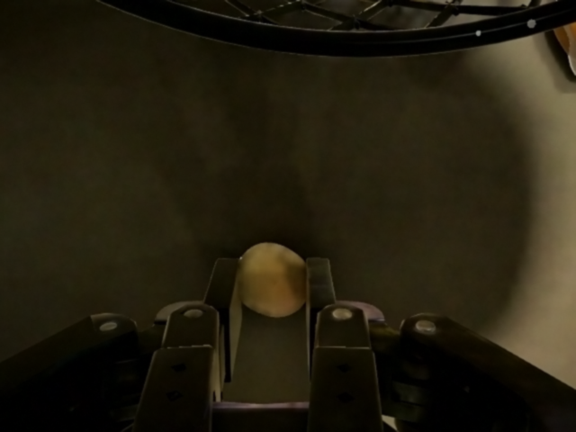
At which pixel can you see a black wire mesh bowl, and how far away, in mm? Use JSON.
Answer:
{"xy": [237, 31], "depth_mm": 70}

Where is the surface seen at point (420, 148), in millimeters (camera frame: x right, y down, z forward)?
(41, -21, 177)

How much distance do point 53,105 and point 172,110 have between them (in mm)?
36

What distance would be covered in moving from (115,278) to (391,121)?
10.4 centimetres

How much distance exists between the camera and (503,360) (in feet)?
0.374

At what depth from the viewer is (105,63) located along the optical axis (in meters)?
0.170

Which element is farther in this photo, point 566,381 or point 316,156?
point 566,381

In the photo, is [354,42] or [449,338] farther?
[449,338]

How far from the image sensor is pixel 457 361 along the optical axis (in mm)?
116

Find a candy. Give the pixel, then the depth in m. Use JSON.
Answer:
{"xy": [275, 281], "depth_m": 0.173}

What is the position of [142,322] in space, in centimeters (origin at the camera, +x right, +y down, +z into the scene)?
(-5.0, 3.6, 19.5)

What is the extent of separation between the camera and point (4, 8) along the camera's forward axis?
0.543 feet

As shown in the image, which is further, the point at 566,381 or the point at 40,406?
the point at 566,381

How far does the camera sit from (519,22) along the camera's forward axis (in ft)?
0.222

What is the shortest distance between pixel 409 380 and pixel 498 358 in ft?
0.075

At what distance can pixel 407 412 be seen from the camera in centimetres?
12.9

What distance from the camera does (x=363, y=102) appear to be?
0.173 m

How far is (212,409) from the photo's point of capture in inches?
4.07

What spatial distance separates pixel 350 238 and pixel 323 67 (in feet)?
0.181
